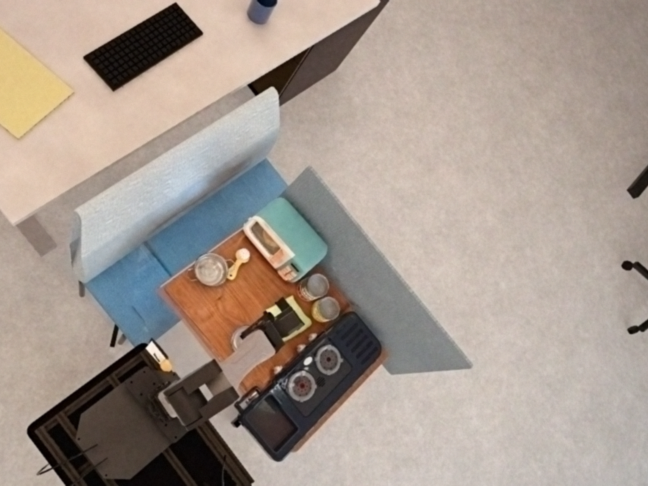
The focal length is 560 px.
Prompt: Tell me if the teal toy microwave seen at (298, 245) is beyond 0.76 metres from the camera.
Response: Yes.

Prompt: Need depth of the yellow pineapple can seen at (324, 309) from the camera.
Response: Approximately 1.64 metres.

Prompt: Can you tell how far the black keyboard seen at (119, 58) is from the camera?
Response: Approximately 1.64 metres.

Prompt: What's the distance from my viewpoint to the point at (237, 57)?
Response: Approximately 1.81 metres.

Prompt: Give me the depth of the silver pot seen at (213, 275).
Response: Approximately 1.58 metres.

Prompt: What depth would a depth sensor at the camera report for the tomato sauce can seen at (313, 285)?
Response: Approximately 1.62 metres.

Prompt: Say how far the tomato sauce can seen at (313, 285) is from the yellow pineapple can seen at (324, 309).
Response: Approximately 0.08 metres.

Prompt: depth from camera for the black toy stove seen at (292, 408)
Response: Approximately 1.53 metres.

